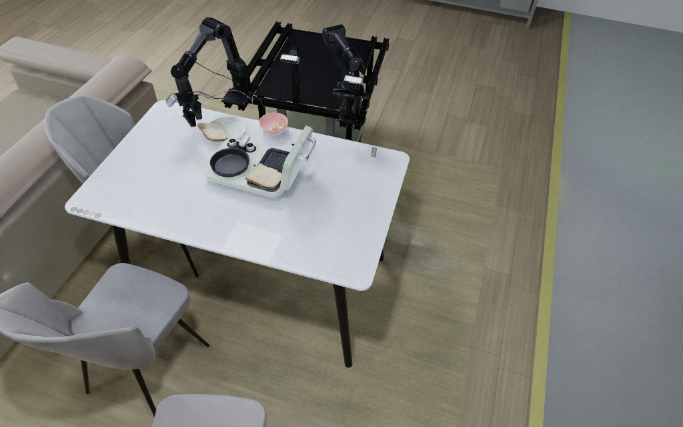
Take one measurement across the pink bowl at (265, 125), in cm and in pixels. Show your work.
True size: about 12.8 cm
Edge pixels: (259, 124), (287, 124)
Apparent size = 287 - 259 = 28 px
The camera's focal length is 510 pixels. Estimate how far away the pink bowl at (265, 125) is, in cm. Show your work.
Distance = focal length * true size / apparent size = 510 * 12.8 / 28 = 233.1 cm
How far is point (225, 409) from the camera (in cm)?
181.5
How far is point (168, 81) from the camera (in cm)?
390.8
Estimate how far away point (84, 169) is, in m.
2.292
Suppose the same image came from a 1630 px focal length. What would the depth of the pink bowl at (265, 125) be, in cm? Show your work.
Distance = focal length * true size / apparent size = 1630 * 12.8 / 28 = 745.1 cm
